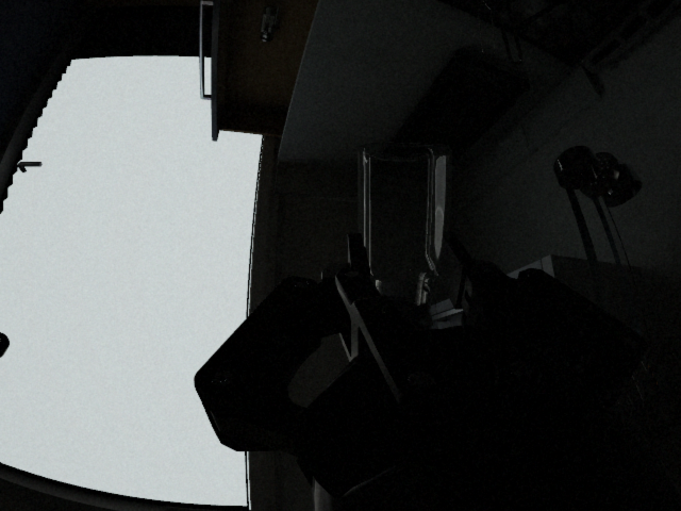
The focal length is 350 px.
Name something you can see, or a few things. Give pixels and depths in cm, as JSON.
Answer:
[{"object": "glass jar", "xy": [402, 185], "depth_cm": 13.9}, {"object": "black griddle tray", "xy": [465, 110], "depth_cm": 79.5}, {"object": "utensil", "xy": [578, 180], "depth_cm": 39.9}]

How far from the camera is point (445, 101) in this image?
0.77m

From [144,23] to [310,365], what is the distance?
1695mm

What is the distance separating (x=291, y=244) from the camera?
100.5cm

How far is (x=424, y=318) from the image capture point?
0.539 feet

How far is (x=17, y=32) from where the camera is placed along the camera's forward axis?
0.68m

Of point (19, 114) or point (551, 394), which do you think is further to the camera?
point (19, 114)

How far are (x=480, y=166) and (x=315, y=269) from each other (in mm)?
612

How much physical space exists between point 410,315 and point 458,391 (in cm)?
8.5

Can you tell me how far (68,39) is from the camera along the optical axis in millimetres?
988

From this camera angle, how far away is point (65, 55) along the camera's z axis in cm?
100.7

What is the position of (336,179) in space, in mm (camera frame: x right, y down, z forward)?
(-12, -242, 1086)

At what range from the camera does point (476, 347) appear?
90mm

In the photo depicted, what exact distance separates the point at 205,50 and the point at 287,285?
5.271ft

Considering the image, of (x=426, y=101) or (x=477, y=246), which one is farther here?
(x=477, y=246)

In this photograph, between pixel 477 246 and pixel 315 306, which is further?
pixel 477 246

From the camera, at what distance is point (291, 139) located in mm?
958

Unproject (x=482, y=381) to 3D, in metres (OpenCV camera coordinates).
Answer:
(0.035, 0.031, 0.077)
